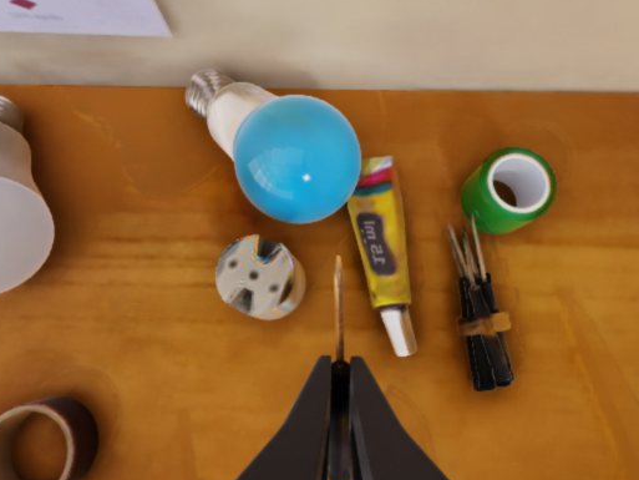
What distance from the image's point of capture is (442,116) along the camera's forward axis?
0.713 feet

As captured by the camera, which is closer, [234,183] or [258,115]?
[258,115]

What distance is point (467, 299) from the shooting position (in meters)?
0.185

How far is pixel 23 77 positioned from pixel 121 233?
0.107 m

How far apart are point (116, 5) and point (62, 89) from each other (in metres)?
0.087

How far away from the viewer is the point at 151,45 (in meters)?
0.193

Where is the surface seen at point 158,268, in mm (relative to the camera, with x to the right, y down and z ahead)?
(-82, 14, 204)

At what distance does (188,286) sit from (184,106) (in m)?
0.101

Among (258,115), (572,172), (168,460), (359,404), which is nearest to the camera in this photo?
(359,404)

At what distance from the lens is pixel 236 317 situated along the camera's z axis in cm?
19.8

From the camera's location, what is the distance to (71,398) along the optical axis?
19.2 centimetres

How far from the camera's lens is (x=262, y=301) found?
15.7 centimetres

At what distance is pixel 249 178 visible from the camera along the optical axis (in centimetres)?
16.5

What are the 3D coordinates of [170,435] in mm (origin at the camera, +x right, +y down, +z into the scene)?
(-69, 91, 188)

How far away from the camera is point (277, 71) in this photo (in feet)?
0.688

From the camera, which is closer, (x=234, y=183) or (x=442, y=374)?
(x=442, y=374)

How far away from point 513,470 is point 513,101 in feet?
0.631

